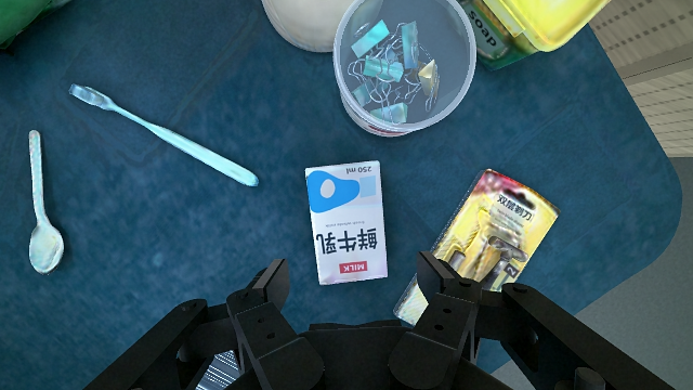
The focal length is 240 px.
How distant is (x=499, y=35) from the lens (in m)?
0.19

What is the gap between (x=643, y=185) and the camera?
0.25 m

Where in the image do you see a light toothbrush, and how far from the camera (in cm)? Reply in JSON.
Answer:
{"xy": [166, 134], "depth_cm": 23.5}

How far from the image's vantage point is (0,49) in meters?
0.22

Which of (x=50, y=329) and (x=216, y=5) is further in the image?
(x=50, y=329)

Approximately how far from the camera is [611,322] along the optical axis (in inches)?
42.56

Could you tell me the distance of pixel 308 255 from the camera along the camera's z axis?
259 mm

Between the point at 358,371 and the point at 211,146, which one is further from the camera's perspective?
the point at 211,146

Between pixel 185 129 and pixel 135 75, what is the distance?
0.07 metres

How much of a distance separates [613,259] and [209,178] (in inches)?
17.14

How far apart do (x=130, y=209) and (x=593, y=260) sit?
0.49 m

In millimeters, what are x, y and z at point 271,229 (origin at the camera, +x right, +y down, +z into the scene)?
(-79, 36, 255)

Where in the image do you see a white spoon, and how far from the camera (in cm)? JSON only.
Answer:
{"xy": [47, 262], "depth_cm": 25.0}

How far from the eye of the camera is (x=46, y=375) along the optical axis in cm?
27.6

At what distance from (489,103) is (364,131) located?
0.13 meters

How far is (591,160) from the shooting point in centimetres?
24.7

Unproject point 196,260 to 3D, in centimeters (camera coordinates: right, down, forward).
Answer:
(-16.0, 7.0, 25.9)

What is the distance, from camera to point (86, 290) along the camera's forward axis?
263mm

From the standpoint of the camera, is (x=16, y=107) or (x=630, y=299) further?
(x=630, y=299)
